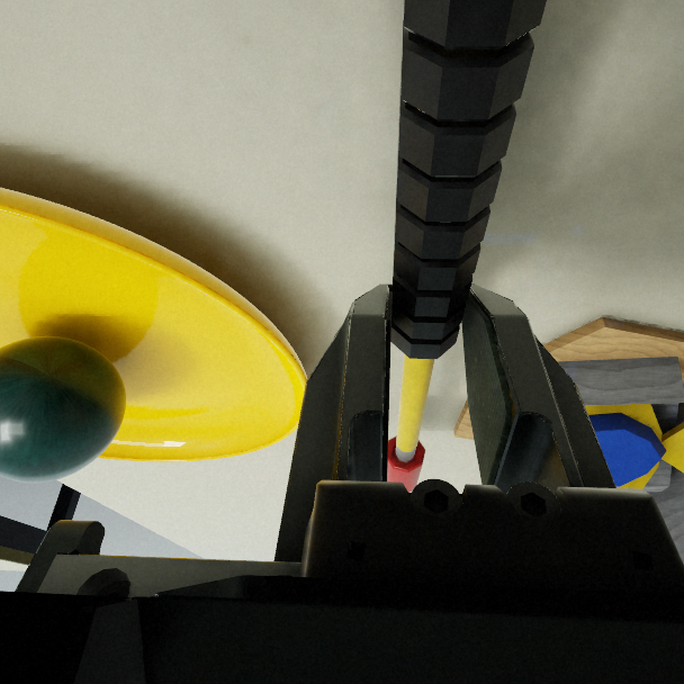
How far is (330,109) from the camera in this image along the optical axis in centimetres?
11.2

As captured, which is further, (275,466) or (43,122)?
(275,466)

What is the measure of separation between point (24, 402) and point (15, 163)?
0.07m

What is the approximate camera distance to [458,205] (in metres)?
0.08

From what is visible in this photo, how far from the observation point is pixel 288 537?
0.07 meters

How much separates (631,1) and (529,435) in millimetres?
85

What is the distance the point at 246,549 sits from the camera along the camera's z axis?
0.73 m

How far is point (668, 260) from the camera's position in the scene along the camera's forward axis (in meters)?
0.15

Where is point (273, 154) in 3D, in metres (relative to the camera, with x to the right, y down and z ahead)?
(-0.017, -0.048, 0.124)

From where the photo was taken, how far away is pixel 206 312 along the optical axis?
0.578 ft

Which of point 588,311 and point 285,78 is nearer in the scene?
point 285,78

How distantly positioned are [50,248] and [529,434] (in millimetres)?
148

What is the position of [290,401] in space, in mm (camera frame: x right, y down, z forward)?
(-23, 27, 221)

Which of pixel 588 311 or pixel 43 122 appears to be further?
pixel 588 311

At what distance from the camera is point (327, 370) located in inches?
3.71

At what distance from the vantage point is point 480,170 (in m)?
0.08

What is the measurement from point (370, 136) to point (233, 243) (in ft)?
0.19

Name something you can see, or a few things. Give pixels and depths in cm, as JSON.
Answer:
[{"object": "dark green avocado", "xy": [50, 417], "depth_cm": 16.1}]
